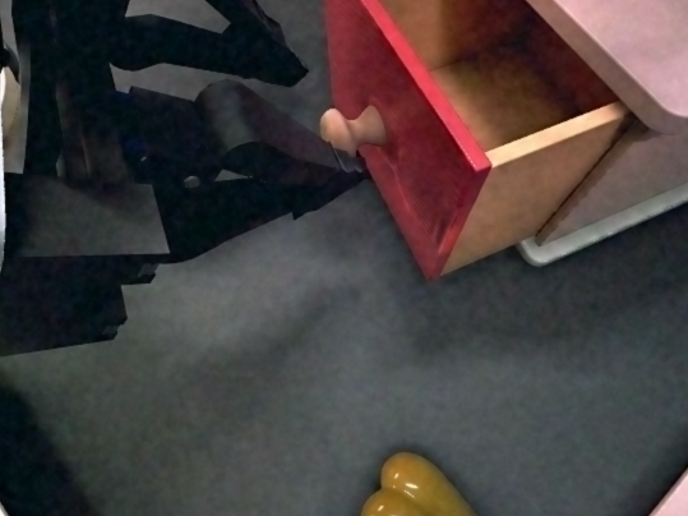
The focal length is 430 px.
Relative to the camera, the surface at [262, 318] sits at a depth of 8.1in.
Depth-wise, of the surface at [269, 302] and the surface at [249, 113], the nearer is the surface at [249, 113].
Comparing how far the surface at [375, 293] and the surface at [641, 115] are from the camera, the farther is the surface at [375, 293].
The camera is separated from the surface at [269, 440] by 7.4in.
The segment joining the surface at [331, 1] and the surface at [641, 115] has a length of 5.0in.
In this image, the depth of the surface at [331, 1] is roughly 7.0in.
